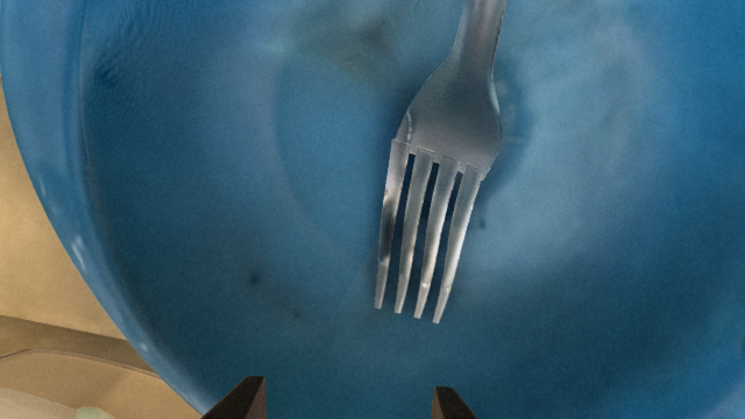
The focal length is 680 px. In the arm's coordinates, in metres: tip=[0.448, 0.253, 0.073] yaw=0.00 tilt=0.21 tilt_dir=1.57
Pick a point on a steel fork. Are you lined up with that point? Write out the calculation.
Steel fork: at (454, 116)
Spot straight below the gripper: (358, 269)
Gap right in the image ≈ 0.021 m
Gap up in the image ≈ 0.044 m
Image right, in the arm's axes = (cos(yaw), sin(yaw)) = (cos(0.00), sin(0.00)) = (1.000, 0.000)
Image up, in the arm's axes = (-sin(yaw), cos(yaw)) = (0.000, 1.000)
Move = gap right × image right + gap up × image up = 0.021 × (1.000, 0.000) + 0.044 × (0.000, 1.000) = (0.021, 0.044) m
Goal = tip + move = (0.448, 0.253) + (0.021, 0.044) = (0.469, 0.297) m
Length of the move = √(0.021² + 0.044²) = 0.049 m
Lined up (within 0.02 m)? 0.049 ≥ 0.02, so no
